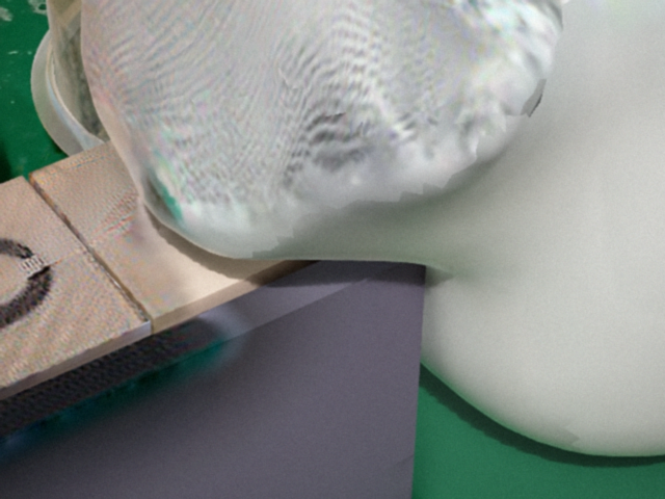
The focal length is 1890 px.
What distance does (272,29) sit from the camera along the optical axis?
0.333m

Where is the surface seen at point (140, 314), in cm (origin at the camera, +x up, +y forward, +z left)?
(-1.3, 36.5, 3.7)

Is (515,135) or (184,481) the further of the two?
(184,481)

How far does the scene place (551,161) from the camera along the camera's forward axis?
0.337m

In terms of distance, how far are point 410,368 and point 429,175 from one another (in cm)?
10.1

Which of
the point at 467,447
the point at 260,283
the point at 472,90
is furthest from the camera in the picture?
the point at 467,447

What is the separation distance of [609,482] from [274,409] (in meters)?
0.099

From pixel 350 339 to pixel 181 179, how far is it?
58 mm

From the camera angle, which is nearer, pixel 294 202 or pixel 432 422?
pixel 294 202

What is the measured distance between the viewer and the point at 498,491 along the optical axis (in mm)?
441

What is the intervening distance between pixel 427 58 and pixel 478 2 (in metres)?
0.013

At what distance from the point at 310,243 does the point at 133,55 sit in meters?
0.053

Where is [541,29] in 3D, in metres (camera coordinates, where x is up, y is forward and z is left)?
(0.036, 0.314, -0.035)

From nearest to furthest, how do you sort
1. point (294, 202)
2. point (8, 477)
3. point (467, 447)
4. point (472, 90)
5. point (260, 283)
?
point (472, 90), point (294, 202), point (8, 477), point (260, 283), point (467, 447)

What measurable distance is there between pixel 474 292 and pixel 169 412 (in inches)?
2.59

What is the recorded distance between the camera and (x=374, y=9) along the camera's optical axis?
31.9cm

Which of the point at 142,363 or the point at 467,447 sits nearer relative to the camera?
the point at 142,363

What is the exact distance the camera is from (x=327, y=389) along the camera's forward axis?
1.286ft

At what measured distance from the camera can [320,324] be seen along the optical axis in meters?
0.377

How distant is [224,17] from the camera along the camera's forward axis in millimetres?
344

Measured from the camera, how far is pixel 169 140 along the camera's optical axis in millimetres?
350

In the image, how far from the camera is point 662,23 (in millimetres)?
336

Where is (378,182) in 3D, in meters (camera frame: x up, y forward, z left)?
(0.011, 0.315, -0.008)
